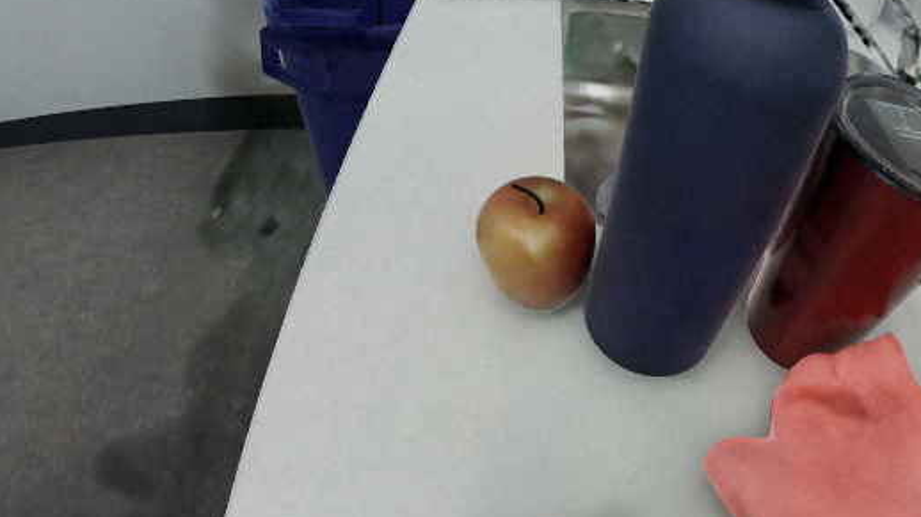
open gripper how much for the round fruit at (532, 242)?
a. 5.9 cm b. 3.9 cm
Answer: a
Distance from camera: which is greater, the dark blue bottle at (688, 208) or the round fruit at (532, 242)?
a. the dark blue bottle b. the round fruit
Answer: b
